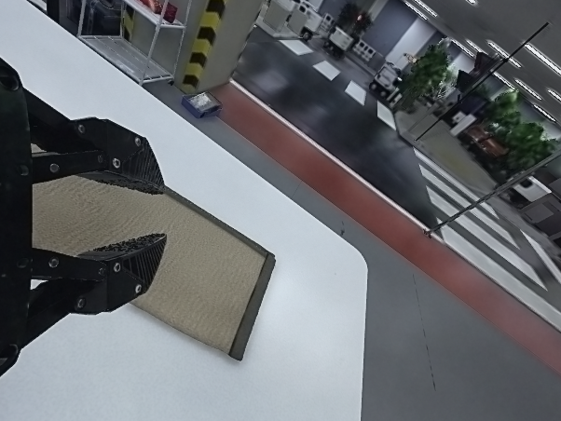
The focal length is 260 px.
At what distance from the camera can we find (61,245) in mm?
241

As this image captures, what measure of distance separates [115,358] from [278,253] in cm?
25.0

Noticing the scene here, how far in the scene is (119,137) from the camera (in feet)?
0.402

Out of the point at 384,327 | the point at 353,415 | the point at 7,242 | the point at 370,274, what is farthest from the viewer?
the point at 370,274

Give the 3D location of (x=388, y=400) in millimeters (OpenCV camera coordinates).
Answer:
(516, 939, 1329)

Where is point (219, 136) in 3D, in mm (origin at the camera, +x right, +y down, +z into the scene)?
(-508, -599, 1997)

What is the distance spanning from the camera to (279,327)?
33.4 centimetres

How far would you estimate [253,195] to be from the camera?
0.473 meters

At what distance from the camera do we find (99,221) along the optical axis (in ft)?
0.918

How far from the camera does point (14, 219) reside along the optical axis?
0.059 meters

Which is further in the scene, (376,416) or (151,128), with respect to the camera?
(376,416)

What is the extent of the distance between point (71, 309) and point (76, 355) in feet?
0.557

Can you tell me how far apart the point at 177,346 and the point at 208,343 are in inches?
1.23

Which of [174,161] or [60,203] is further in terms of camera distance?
[174,161]

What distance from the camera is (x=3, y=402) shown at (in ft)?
0.554

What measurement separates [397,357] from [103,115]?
1.805 metres

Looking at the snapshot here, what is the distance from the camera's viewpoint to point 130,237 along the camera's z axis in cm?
28.9
